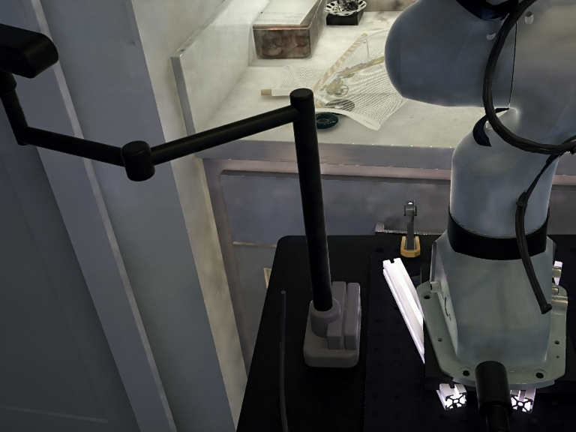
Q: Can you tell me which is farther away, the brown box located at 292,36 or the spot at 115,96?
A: the brown box located at 292,36
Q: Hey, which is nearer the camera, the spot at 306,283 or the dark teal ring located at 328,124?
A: the spot at 306,283
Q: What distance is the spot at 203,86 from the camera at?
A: 125.1 cm
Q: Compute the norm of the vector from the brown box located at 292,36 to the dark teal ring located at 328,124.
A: 32.9 cm
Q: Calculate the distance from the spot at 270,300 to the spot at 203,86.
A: 45.2 cm
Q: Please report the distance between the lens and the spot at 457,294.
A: 79.8 cm
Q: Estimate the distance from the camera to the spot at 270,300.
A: 100.2 cm
